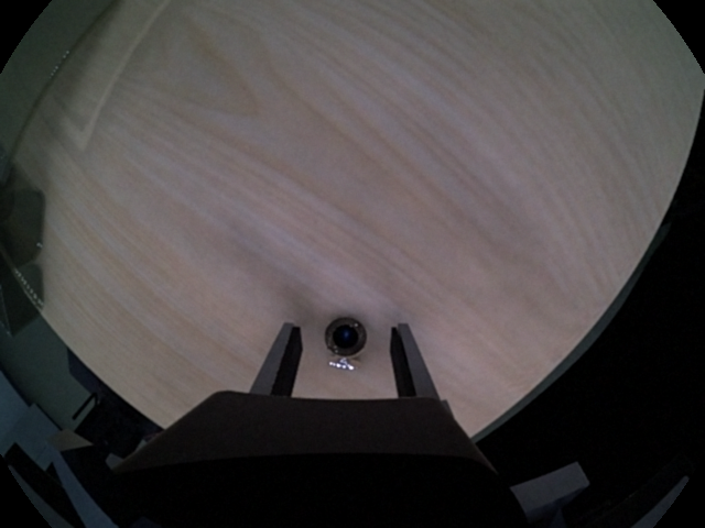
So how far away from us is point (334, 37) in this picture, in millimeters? 80
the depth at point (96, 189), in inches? 3.8
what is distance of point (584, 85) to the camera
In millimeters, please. 80
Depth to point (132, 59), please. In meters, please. 0.076
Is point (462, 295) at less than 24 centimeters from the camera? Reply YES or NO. YES.
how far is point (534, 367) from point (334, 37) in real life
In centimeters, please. 19.8
